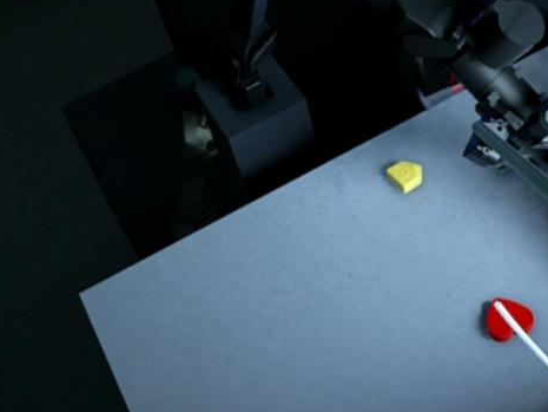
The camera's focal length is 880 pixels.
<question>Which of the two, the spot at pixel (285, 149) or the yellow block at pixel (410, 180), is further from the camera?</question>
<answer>spot at pixel (285, 149)</answer>
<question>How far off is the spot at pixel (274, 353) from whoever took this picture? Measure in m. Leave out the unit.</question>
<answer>1.14</answer>
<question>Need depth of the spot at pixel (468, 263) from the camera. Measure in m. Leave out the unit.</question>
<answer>1.16</answer>
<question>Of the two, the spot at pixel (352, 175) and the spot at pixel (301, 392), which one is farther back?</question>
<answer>spot at pixel (352, 175)</answer>
